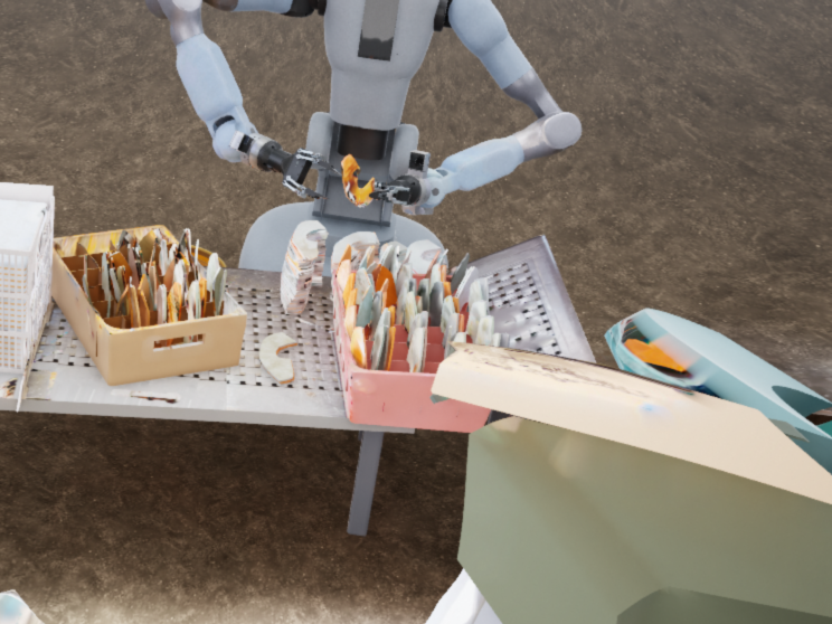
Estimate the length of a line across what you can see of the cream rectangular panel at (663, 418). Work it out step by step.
Physical size ≈ 66.1 cm
Opposite edges: (446, 358), (815, 461)
Apparent size = √((815 - 446)² + (461 - 358)²) = 383 px
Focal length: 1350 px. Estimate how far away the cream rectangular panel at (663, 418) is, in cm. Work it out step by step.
Depth = focal length × physical size / apparent size = 1350 × 66.1 / 383 = 233.0 cm
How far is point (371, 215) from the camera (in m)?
3.56
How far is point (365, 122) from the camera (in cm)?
327.1
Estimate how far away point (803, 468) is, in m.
2.28
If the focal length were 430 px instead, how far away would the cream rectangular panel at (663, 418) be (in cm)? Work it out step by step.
Depth = focal length × physical size / apparent size = 430 × 66.1 / 383 = 74.2 cm
